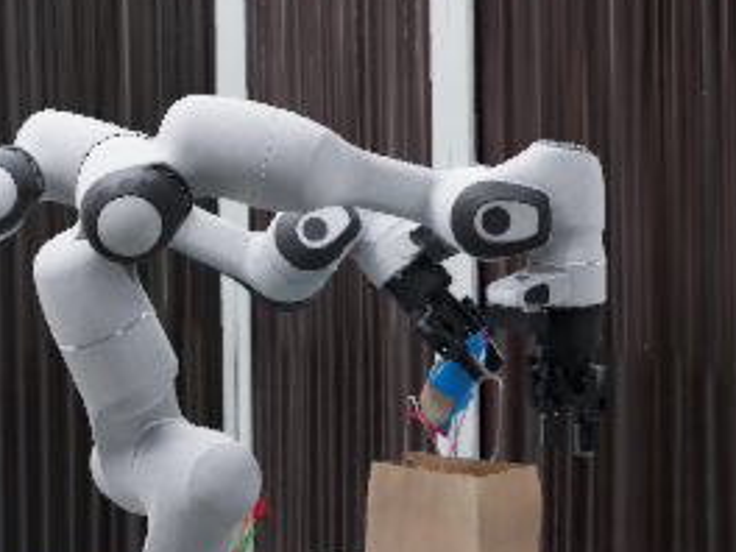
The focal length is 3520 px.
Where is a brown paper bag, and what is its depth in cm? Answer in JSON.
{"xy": [469, 539], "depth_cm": 435.0}
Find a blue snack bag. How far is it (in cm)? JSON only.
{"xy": [444, 388], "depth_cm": 433.9}
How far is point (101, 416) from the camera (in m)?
3.853
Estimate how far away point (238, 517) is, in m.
3.844
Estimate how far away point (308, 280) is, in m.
4.311
